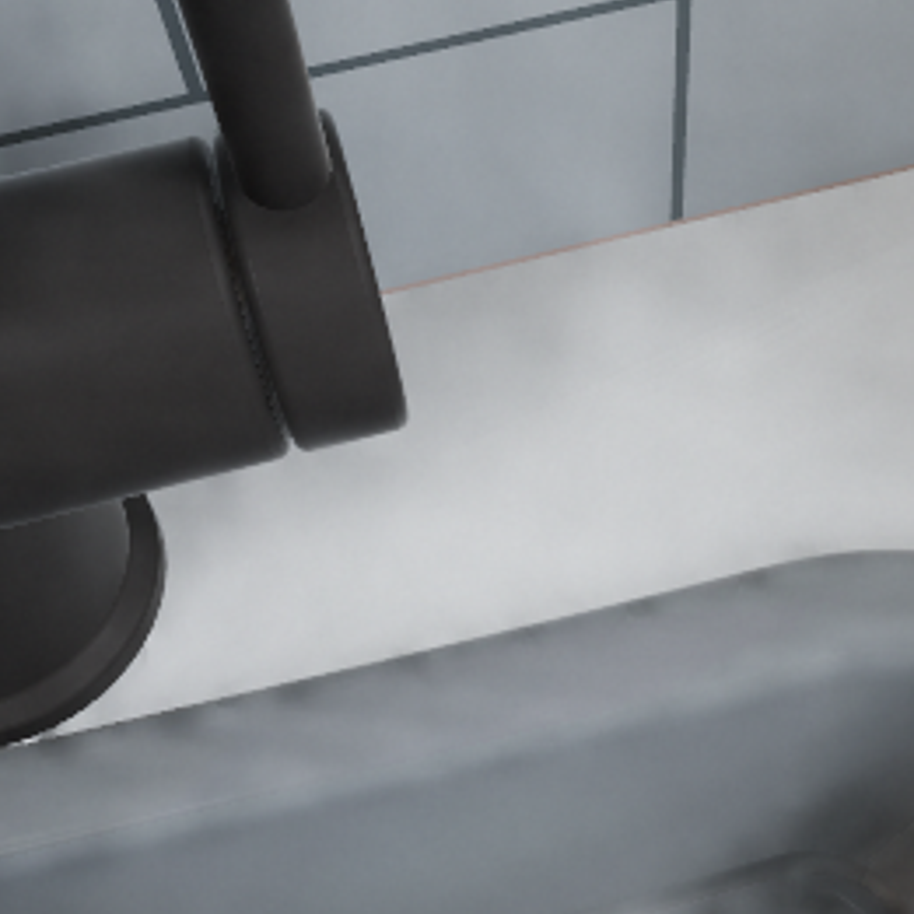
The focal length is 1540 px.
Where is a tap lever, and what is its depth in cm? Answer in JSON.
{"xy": [239, 29], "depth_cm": 10.6}
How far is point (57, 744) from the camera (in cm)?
15.1
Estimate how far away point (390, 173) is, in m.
0.166
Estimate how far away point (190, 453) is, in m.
0.128
